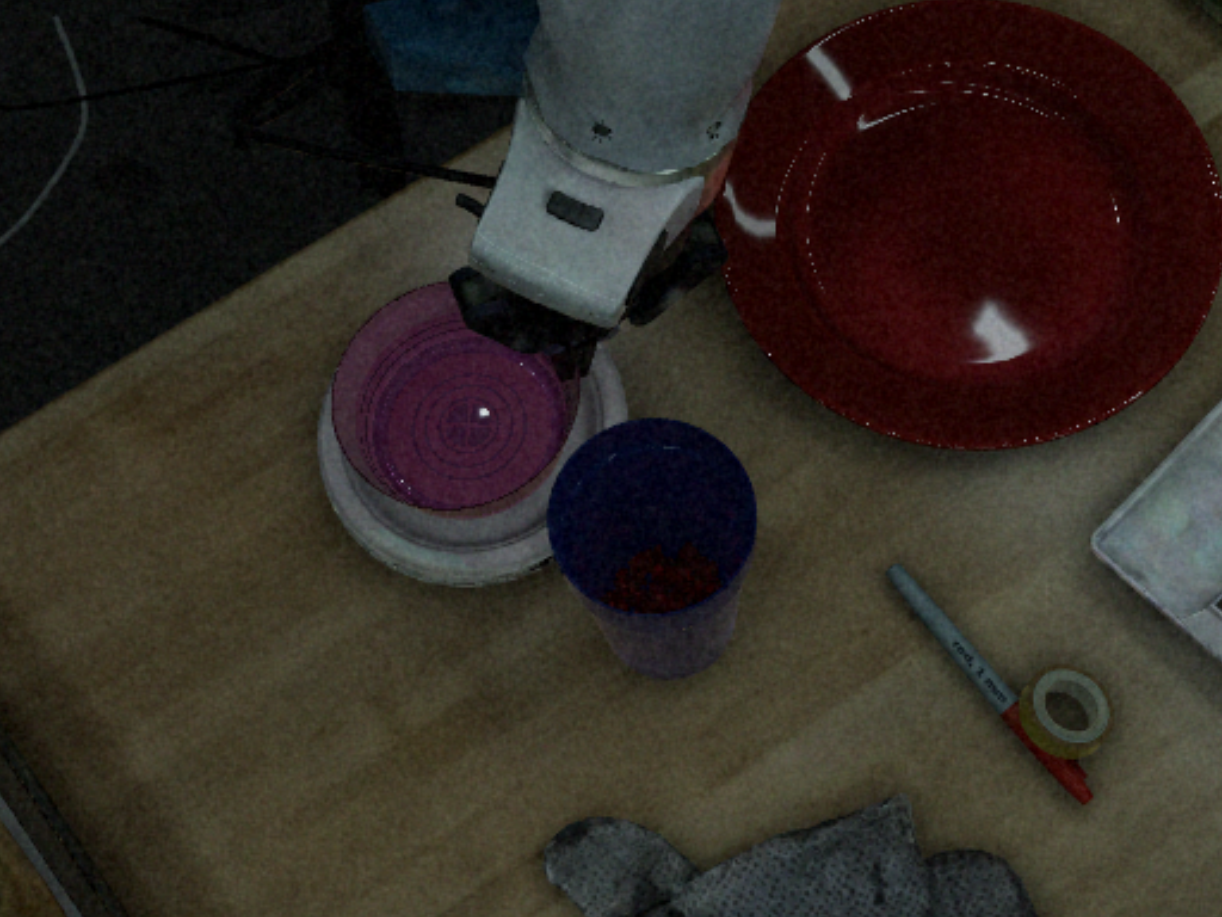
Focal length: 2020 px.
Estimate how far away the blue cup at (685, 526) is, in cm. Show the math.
Actual span ≈ 8.9 cm
Opposite edges: (580, 600), (750, 482)
Span in pixels = √((750 - 580)² + (600 - 482)²) = 207 px
Depth = focal length × actual span / span in pixels = 2020 × 8.9 / 207 = 86.9 cm
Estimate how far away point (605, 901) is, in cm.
92.3
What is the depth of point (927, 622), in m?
0.96
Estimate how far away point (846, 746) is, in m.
0.95
